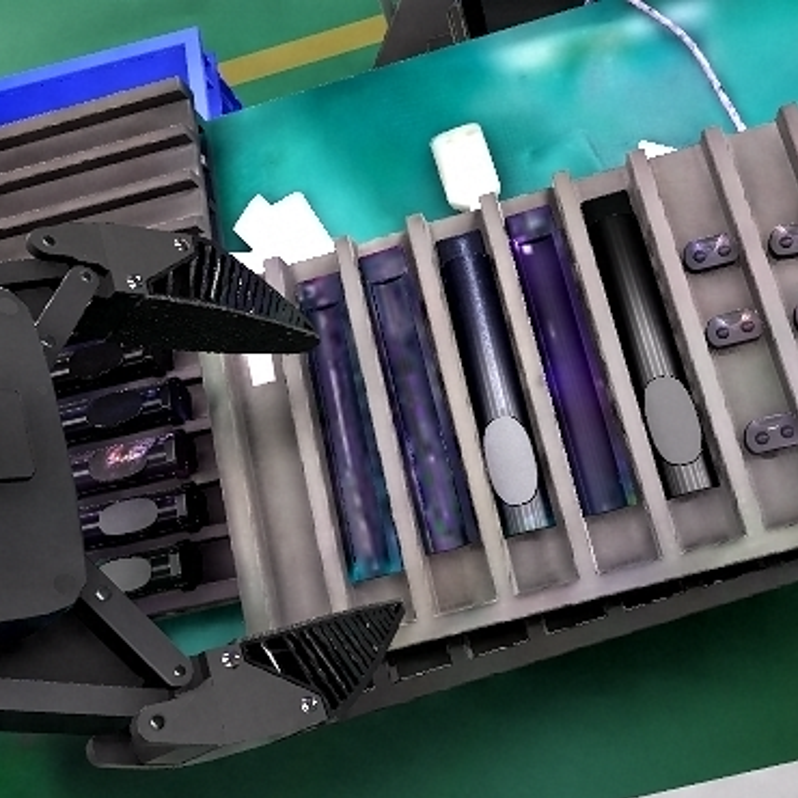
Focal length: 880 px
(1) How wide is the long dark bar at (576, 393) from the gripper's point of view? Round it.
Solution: Around 2 centimeters
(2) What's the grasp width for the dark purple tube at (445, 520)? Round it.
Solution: Around 2 centimeters
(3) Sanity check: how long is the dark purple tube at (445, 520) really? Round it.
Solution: Around 13 centimeters
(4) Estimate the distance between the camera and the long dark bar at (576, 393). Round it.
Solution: Around 35 centimeters
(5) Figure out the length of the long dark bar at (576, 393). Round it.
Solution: Around 13 centimeters
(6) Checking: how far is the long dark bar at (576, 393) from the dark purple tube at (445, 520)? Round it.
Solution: Around 7 centimeters
